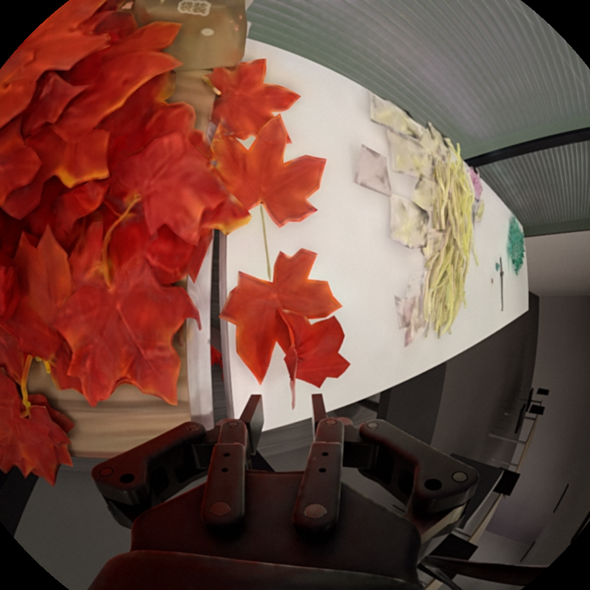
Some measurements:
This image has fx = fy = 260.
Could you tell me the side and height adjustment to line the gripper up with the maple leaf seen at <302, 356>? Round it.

Slide 1 centimeter right and 1 centimeter up.

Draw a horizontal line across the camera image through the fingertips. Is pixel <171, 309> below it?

No.

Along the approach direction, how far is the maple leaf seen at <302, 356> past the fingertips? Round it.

Roughly 9 centimeters.

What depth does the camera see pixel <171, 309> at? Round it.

Somewhere near 18 centimeters.

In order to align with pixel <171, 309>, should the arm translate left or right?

left

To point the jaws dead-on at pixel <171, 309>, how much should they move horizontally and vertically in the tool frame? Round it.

Go 9 centimeters left and 6 centimeters up.

